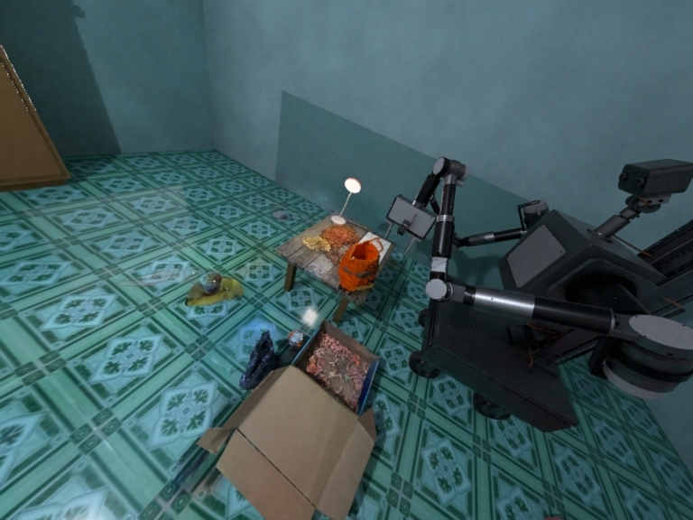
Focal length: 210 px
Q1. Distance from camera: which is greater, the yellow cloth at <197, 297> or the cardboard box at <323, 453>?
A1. the yellow cloth

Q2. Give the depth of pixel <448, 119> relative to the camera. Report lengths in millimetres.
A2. about 1368 millimetres

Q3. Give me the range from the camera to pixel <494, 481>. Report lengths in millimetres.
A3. about 852 millimetres

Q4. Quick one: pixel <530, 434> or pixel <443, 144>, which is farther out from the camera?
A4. pixel <443, 144>

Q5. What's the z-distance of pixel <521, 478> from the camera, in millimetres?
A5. about 890 millimetres

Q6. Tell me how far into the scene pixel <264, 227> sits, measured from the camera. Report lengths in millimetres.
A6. about 1607 millimetres

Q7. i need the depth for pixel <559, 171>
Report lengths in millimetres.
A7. about 1253 millimetres

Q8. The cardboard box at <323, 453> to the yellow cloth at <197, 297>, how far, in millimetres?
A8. about 873 millimetres

